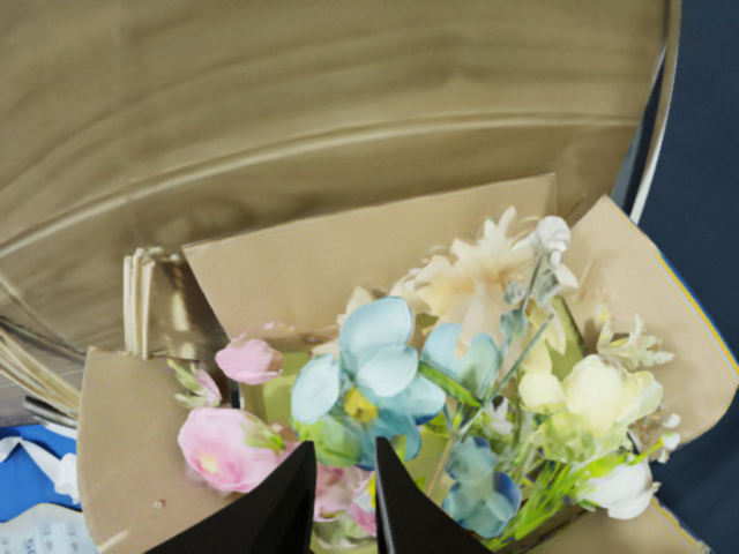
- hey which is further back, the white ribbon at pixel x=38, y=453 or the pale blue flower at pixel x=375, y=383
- Farther: the white ribbon
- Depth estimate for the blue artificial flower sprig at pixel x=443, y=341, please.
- Maybe 15.0 centimeters.
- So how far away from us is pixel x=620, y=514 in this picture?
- Close to 11.6 centimeters.
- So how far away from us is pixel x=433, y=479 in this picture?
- Its depth is about 12.4 centimeters.
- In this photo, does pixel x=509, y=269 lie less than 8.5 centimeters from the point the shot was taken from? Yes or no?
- No
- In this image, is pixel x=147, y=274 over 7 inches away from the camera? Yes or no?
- No
